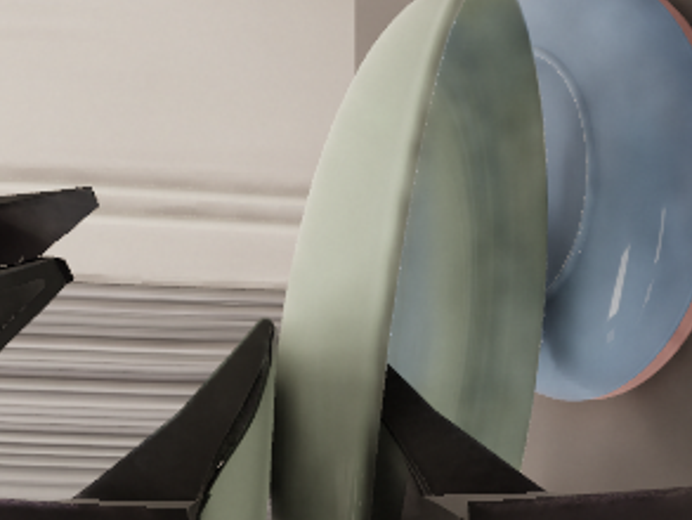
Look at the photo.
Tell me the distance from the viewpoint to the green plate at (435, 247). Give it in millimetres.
Approximately 197 millimetres.
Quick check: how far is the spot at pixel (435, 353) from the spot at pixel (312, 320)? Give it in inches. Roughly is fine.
Roughly 5 inches.
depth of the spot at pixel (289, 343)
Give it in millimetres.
Depth: 100 millimetres.
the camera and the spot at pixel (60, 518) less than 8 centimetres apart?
Yes.
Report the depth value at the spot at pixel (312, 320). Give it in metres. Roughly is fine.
It's roughly 0.10 metres from the lens.
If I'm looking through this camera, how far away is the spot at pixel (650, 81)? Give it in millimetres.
About 221 millimetres from the camera.
